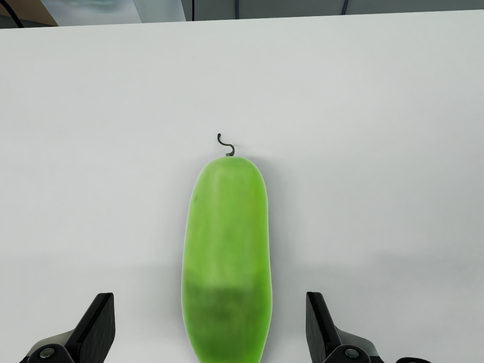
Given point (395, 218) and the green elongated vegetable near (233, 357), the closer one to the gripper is the green elongated vegetable near (233, 357).
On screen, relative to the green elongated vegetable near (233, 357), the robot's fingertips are higher.
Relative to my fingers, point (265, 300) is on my right.
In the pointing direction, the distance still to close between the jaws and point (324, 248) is 0.07 metres.
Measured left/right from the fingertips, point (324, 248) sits 0.07 metres right.
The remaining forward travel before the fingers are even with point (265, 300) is 0.02 metres.
